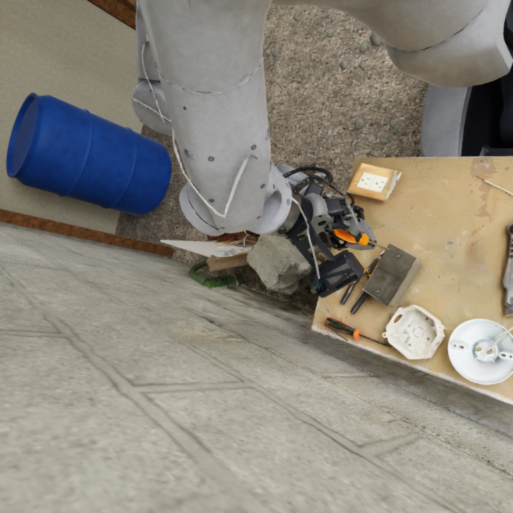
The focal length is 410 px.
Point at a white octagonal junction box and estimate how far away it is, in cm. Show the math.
Location: (417, 343)
Edge pixels: (400, 352), (429, 313)
Span in the image = sqrt((429 - 400)^2 + (352 - 313)^2) = 49 px
True span: about 9.2 cm
Distance = focal length * true span / span in the image = 410 * 9.2 / 49 = 77.0 cm
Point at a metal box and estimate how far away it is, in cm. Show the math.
Location: (397, 298)
Edge pixels: (393, 305), (420, 261)
Span in the image = sqrt((420 - 393)^2 + (305 - 261)^2) = 52 px
True span: about 10.0 cm
Distance = focal length * true span / span in the image = 410 * 10.0 / 52 = 78.8 cm
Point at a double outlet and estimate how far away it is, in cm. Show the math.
Location: (380, 180)
Edge pixels: (370, 198), (378, 166)
Span in the image = sqrt((378 - 370)^2 + (198 - 166)^2) = 33 px
True span: about 7.1 cm
Distance = focal length * true span / span in the image = 410 * 7.1 / 33 = 88.2 cm
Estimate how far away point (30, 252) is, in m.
1.386
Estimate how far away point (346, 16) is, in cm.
202.5
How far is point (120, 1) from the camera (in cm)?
200.8
